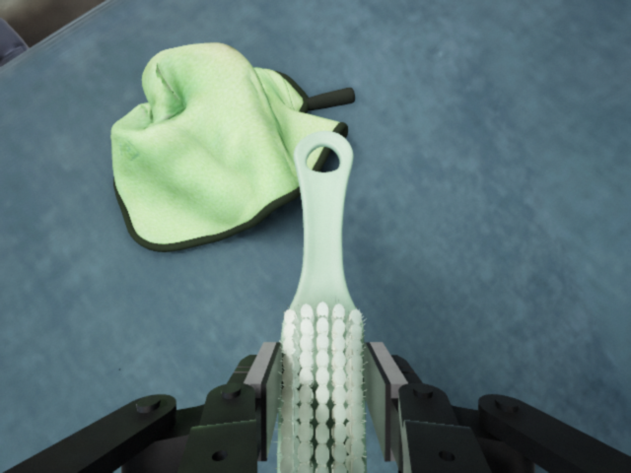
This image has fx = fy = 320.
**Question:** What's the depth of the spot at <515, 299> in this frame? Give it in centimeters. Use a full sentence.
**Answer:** The spot at <515, 299> sits 25.5 centimetres from the camera.

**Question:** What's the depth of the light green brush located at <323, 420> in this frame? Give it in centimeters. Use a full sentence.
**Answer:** The light green brush located at <323, 420> sits 11.0 centimetres from the camera.

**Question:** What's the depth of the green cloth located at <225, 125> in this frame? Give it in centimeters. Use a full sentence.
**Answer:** The green cloth located at <225, 125> sits 23.8 centimetres from the camera.

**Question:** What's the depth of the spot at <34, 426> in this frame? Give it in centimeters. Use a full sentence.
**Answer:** The spot at <34, 426> sits 24.6 centimetres from the camera.

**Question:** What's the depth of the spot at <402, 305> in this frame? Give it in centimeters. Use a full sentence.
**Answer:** The spot at <402, 305> sits 25.8 centimetres from the camera.

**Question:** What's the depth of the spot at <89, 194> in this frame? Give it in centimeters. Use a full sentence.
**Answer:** The spot at <89, 194> sits 30.0 centimetres from the camera.

